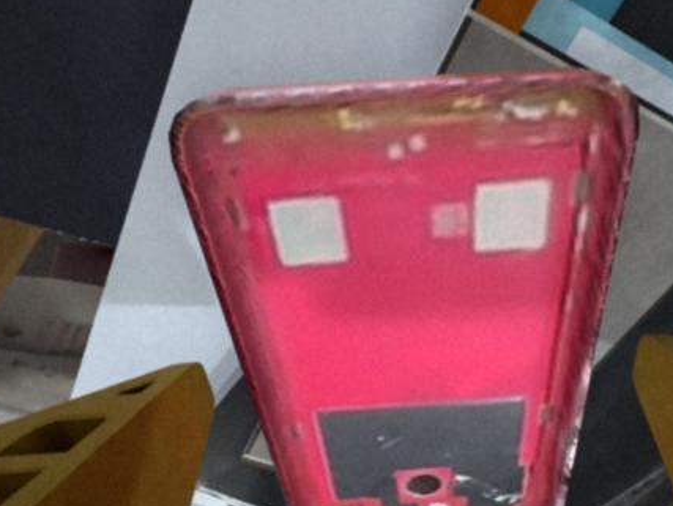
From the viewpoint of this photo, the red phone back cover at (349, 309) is 10 cm away.
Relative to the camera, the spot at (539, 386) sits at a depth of 10 cm.
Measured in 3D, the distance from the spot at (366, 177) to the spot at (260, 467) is 10 cm.
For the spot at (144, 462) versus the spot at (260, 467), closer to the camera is the spot at (144, 462).
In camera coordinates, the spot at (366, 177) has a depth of 8 cm.
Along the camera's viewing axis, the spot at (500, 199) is 8 cm out.
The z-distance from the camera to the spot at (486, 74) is 6 cm.
